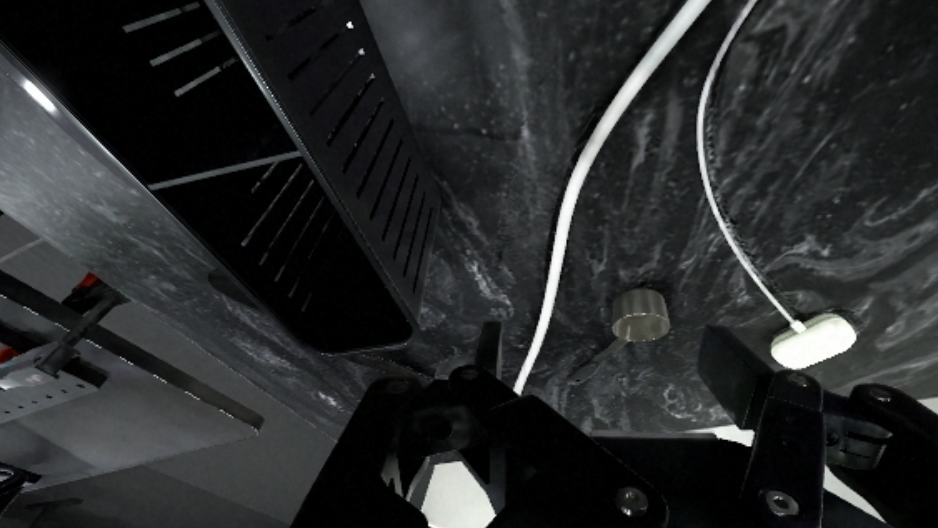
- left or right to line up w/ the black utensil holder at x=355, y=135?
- Left
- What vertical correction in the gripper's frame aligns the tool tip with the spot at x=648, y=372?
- Down by 13.6 cm
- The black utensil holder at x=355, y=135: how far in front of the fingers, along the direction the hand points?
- 1.8 cm
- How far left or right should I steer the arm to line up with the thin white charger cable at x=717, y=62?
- Right by 6.5 cm
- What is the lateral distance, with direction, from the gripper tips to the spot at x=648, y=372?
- Right by 9.5 cm
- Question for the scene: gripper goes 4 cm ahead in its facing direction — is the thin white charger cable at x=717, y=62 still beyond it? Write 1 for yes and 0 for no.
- 1
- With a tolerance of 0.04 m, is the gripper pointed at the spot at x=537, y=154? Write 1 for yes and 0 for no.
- 0
